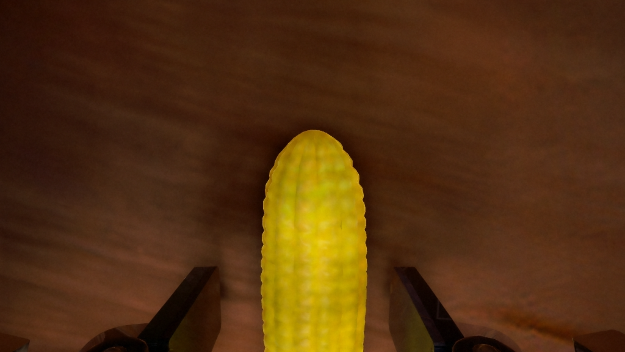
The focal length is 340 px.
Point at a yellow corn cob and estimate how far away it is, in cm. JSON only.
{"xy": [311, 299], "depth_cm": 8.4}
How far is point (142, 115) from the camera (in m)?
0.106
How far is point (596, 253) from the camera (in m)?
0.114
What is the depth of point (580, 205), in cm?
11.1
